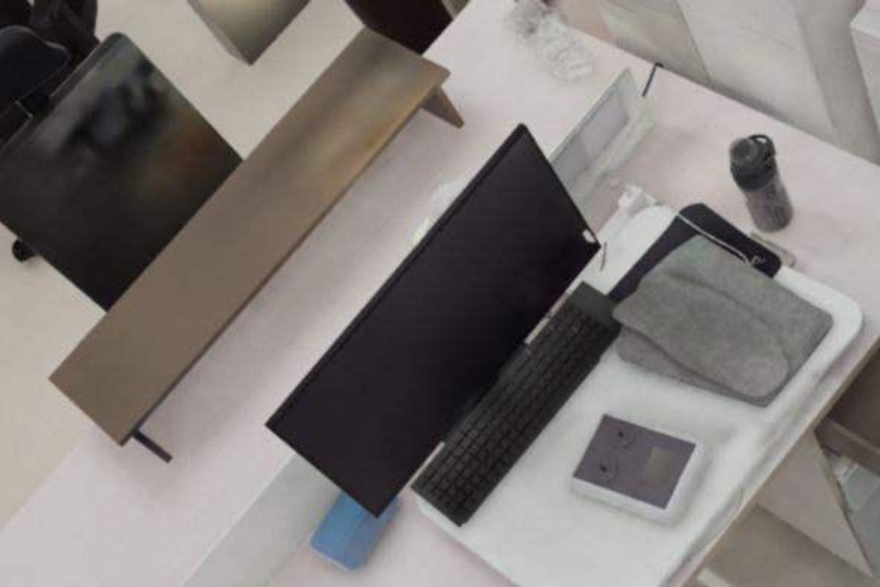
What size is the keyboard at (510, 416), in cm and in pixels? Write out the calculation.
True span ≈ 43.9 cm
Endpoints: (435, 507), (610, 298)
Apparent span = √((610 - 435)² + (507 - 298)²) = 273 px
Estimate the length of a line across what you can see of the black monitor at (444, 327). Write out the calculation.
True span ≈ 55.7 cm
Endpoints: (321, 473), (564, 187)
Apparent span = √((564 - 321)² + (473 - 187)²) = 375 px
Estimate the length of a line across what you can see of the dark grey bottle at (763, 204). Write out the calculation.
True span ≈ 7.0 cm
Endpoints: (747, 211), (788, 194)
Apparent span = √((788 - 747)² + (211 - 194)²) = 44 px
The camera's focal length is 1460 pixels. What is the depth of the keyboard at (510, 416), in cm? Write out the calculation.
Depth = focal length × true span / apparent span = 1460 × 43.9 / 273 = 234.8 cm
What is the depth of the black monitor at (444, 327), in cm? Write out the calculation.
Depth = focal length × true span / apparent span = 1460 × 55.7 / 375 = 216.9 cm
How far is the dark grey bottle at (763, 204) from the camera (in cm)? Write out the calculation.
Depth = focal length × true span / apparent span = 1460 × 7.0 / 44 = 232.3 cm
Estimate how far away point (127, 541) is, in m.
2.61
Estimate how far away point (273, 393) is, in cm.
264.3
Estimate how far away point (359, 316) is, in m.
2.02
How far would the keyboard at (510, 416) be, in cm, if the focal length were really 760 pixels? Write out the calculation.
Depth = focal length × true span / apparent span = 760 × 43.9 / 273 = 122.2 cm
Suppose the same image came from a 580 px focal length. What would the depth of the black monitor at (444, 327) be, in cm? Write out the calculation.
Depth = focal length × true span / apparent span = 580 × 55.7 / 375 = 86.1 cm
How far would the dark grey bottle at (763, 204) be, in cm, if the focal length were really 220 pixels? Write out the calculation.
Depth = focal length × true span / apparent span = 220 × 7.0 / 44 = 35.0 cm
